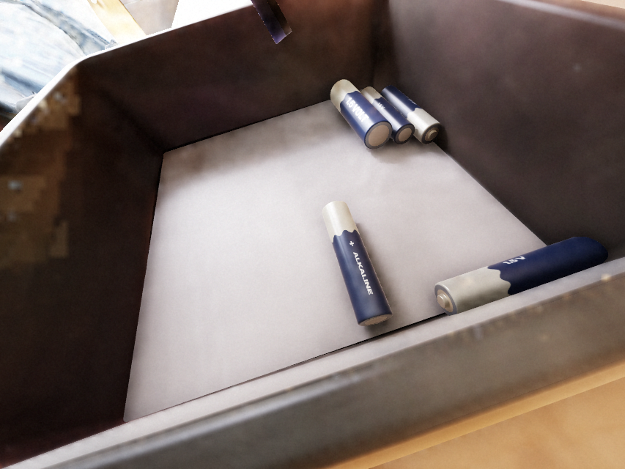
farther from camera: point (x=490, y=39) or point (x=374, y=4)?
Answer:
point (x=374, y=4)
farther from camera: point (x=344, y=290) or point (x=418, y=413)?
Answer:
point (x=344, y=290)
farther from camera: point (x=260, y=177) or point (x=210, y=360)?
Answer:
point (x=260, y=177)
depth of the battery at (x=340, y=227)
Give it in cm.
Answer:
8.0
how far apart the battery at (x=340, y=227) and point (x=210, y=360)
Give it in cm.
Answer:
5.9
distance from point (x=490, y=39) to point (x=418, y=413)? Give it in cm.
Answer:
11.1
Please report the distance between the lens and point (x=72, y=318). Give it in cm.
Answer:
6.5
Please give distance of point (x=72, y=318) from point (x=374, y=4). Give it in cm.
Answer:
18.9
